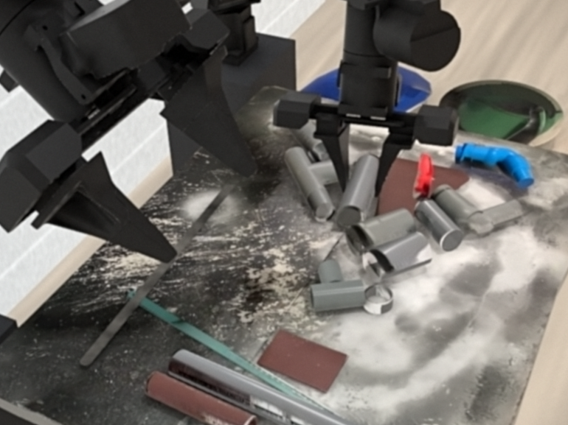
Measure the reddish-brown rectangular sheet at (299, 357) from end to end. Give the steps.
Physical size ~ 7.0 cm
Edge pixels: (269, 344), (337, 374)
Apparent size = sqrt((337 - 269)**2 + (374 - 344)**2) = 74 px
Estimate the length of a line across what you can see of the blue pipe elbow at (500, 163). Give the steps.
Physical size ~ 8.8 cm
Edge pixels: (455, 148), (533, 174)
Apparent size = sqrt((533 - 455)**2 + (174 - 148)**2) = 82 px
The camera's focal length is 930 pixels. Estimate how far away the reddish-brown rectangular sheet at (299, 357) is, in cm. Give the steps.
Depth = focal length * physical size / apparent size = 930 * 7.0 / 74 = 88.0 cm
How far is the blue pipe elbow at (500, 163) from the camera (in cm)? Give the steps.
Depth = focal length * physical size / apparent size = 930 * 8.8 / 82 = 99.8 cm
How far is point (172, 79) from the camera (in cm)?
57.8
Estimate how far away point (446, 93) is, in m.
1.547
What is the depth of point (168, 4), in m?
0.489
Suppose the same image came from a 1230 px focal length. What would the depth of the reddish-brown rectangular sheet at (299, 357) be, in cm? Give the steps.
Depth = focal length * physical size / apparent size = 1230 * 7.0 / 74 = 116.4 cm
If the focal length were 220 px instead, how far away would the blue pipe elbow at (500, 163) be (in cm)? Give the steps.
Depth = focal length * physical size / apparent size = 220 * 8.8 / 82 = 23.6 cm
